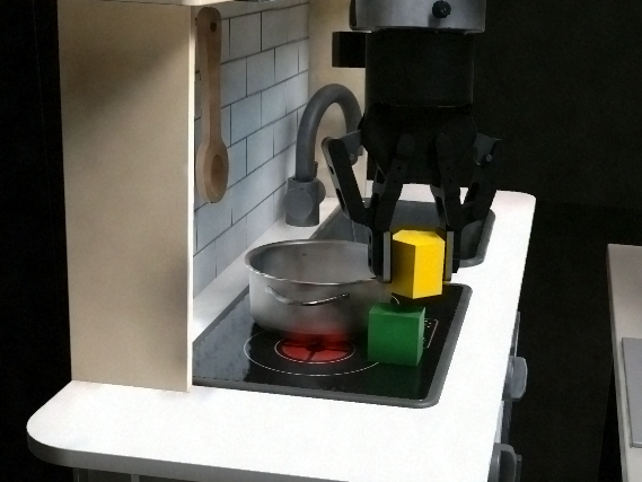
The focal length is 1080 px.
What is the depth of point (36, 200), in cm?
208.7
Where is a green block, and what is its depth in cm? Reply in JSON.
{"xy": [402, 333], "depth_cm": 78.9}
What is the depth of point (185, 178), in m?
0.686
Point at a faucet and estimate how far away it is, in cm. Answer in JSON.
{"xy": [299, 194], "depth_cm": 114.3}
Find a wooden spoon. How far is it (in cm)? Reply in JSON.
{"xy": [214, 176], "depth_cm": 88.7}
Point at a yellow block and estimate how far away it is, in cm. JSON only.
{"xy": [420, 277], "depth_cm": 77.3}
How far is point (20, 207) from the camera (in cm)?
207.3
